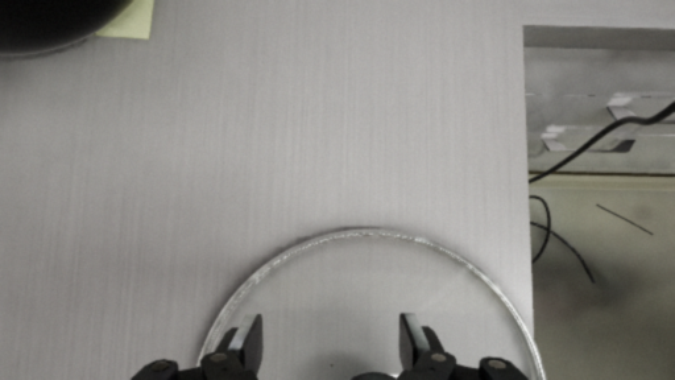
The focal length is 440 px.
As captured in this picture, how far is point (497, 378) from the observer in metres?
0.139

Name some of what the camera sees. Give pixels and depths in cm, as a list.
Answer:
- black cable (636, 120): 49.9 cm

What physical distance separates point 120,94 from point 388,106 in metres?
0.204

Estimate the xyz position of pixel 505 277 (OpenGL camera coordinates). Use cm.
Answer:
(12.4, -6.5, -32.7)

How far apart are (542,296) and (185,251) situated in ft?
3.814

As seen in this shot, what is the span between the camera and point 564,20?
13.93 inches

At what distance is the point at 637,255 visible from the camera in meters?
1.254

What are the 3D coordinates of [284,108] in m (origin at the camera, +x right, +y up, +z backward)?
(-0.041, 0.062, -0.339)

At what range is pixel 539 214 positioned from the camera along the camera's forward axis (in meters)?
1.261

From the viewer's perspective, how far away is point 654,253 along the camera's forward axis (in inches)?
49.43

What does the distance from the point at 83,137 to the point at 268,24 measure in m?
0.164

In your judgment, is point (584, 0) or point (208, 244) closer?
point (208, 244)

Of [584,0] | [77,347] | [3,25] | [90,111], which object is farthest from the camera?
[584,0]

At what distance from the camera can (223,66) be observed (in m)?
0.342

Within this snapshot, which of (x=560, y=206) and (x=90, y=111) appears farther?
(x=560, y=206)

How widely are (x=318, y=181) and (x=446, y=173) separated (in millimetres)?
97

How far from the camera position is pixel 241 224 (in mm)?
327

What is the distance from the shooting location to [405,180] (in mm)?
334
